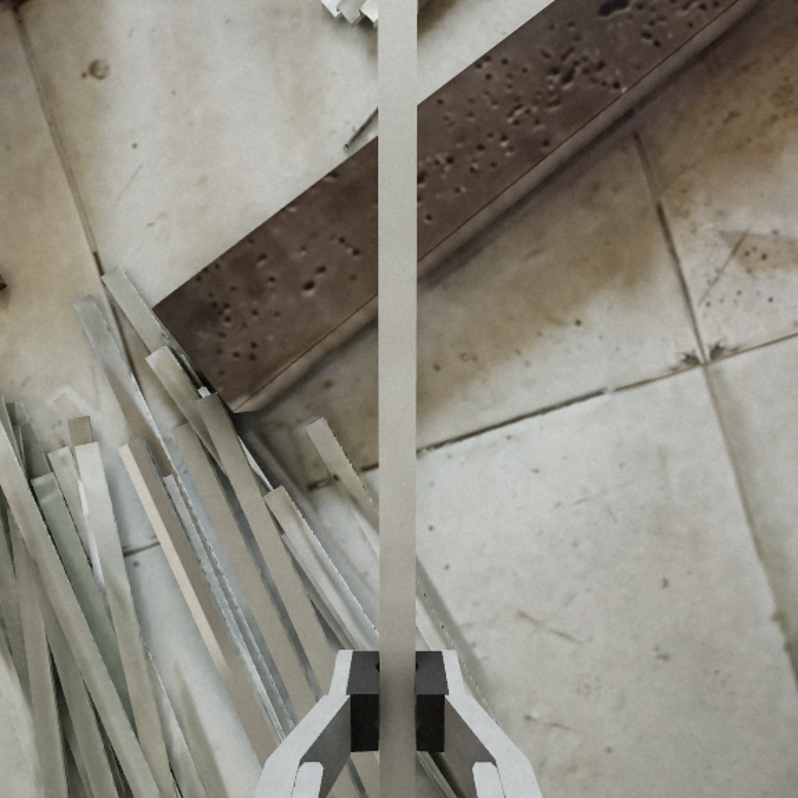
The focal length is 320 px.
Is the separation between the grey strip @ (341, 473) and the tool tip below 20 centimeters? yes
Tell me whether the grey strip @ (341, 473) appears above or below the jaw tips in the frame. above
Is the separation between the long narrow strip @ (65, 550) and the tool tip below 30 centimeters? yes
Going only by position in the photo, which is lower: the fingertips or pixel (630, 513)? the fingertips
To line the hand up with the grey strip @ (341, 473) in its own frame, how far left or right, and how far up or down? 3.0 centimeters left and 4.8 centimeters up
